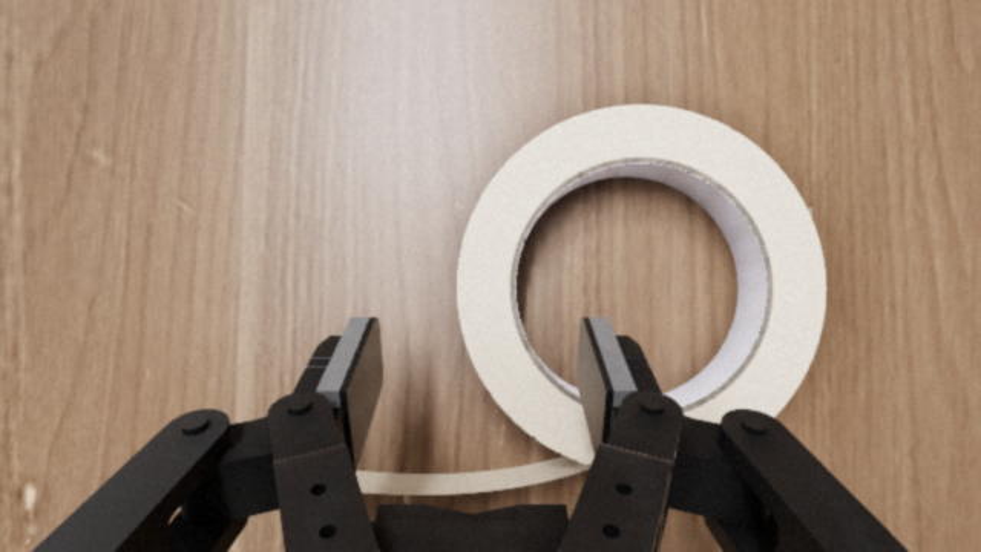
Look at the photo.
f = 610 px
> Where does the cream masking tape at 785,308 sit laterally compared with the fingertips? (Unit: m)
0.096 m right
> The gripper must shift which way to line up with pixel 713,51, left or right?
Right
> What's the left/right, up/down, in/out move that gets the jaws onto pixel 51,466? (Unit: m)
0.154 m left, 0.065 m down, 0.030 m forward
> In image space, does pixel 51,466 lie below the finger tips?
Yes
